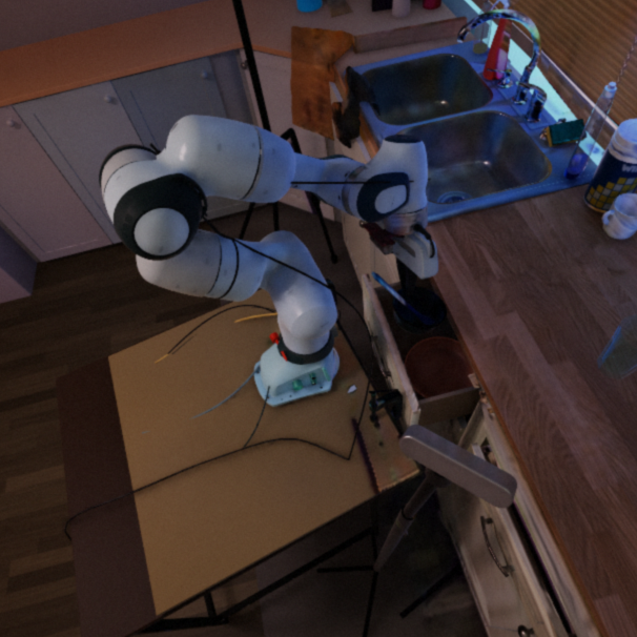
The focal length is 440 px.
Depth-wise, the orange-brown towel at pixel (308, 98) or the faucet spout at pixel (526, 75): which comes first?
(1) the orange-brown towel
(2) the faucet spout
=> (2)
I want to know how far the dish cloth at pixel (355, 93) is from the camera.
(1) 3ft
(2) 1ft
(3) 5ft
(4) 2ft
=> (3)
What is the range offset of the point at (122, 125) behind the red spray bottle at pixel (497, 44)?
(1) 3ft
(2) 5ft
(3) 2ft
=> (3)
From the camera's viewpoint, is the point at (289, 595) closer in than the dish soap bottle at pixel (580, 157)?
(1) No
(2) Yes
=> (1)
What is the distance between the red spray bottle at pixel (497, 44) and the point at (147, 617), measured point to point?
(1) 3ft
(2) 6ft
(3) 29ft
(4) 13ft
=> (2)
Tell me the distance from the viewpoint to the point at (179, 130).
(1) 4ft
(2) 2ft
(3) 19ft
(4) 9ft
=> (2)
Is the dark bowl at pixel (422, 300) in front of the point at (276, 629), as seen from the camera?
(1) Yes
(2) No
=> (1)
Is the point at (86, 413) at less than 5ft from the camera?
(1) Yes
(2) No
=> (1)
